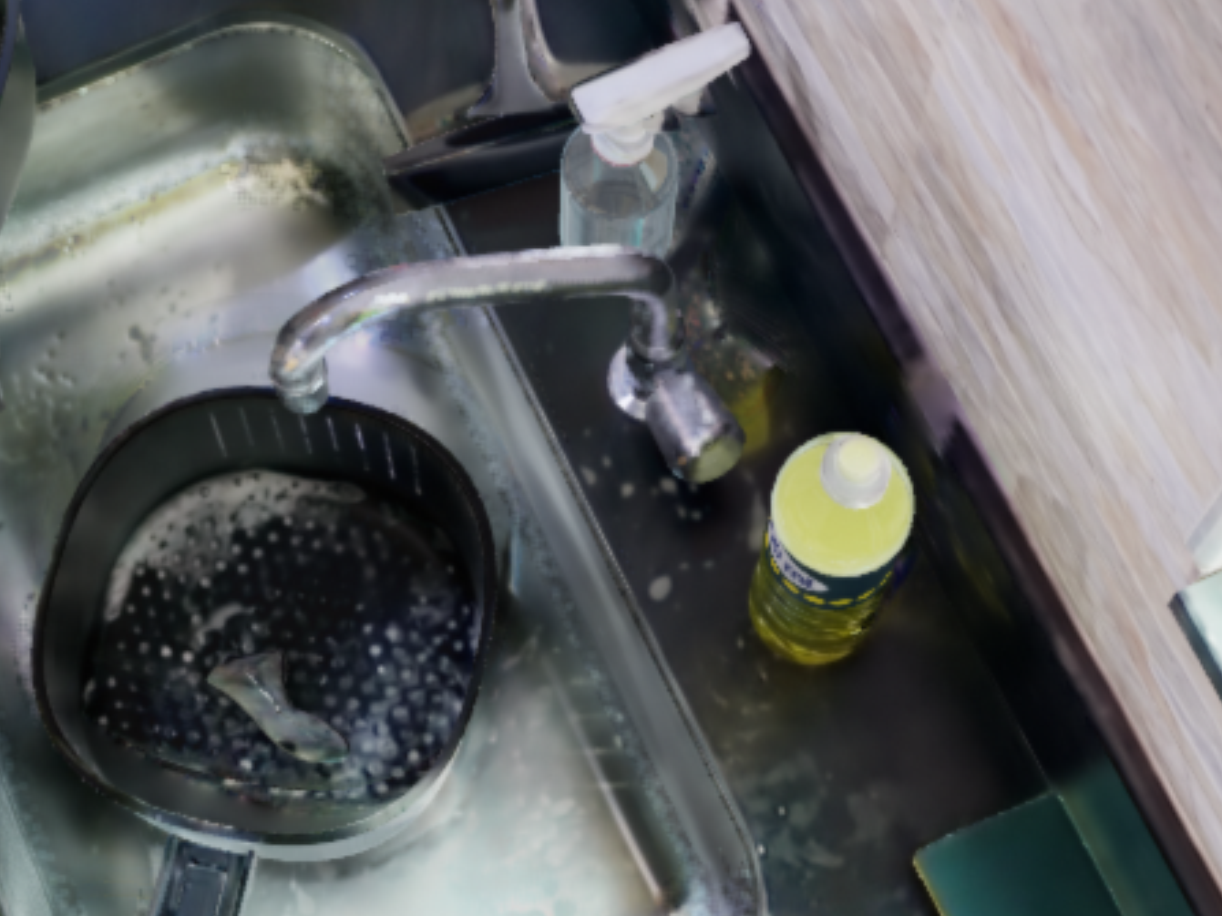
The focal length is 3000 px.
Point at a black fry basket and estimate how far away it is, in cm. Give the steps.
Position in the image: (255, 520)
Opposite edges: (33, 622), (470, 719)
Size in the image = √((470 - 33)² + (719 - 622)²) = 448 px
Physical size ≈ 21.2 cm
Depth = focal length · physical size / size in the image = 3000 · 21.2 / 448 = 142.0 cm
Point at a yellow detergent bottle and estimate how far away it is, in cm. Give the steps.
Position in the image: (810, 564)
Opposite edges: (765, 527), (893, 570)
Size in the image = √((893 - 765)² + (570 - 527)²) = 135 px
Physical size ≈ 5.4 cm
Depth = focal length · physical size / size in the image = 3000 · 5.4 / 135 = 120.0 cm
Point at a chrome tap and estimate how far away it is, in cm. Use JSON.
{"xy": [657, 337], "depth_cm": 130.0}
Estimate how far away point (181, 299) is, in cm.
159.1
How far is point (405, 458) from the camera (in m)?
1.476
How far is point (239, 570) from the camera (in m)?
1.531
